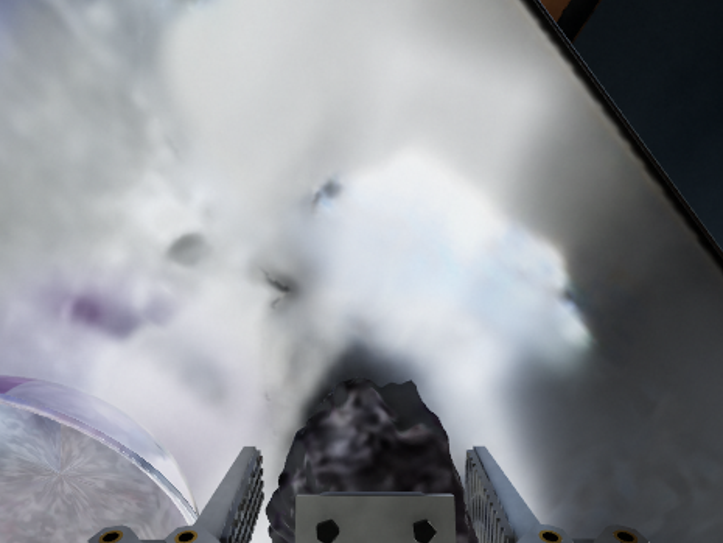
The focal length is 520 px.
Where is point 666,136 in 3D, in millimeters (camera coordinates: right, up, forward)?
(381, 167, 664)

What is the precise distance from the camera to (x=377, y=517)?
85 mm

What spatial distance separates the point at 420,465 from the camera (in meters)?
0.202

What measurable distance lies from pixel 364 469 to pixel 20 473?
6.98 inches

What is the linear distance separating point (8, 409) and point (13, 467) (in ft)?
0.122

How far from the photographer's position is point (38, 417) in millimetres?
235

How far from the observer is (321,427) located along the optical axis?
21.4cm

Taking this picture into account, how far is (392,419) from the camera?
8.25 inches

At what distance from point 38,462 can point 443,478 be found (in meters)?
0.197

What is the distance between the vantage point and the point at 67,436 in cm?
24.0

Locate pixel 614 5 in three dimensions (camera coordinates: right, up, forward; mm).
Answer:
(288, 300, 614)

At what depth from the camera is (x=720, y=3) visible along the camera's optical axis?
2.015 feet

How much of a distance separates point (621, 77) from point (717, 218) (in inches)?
9.41

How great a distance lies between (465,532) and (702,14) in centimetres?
66.8

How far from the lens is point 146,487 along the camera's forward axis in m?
0.250

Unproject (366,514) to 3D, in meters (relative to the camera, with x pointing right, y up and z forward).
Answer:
(0.001, -0.041, 0.085)

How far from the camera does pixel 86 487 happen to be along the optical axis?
0.253 meters
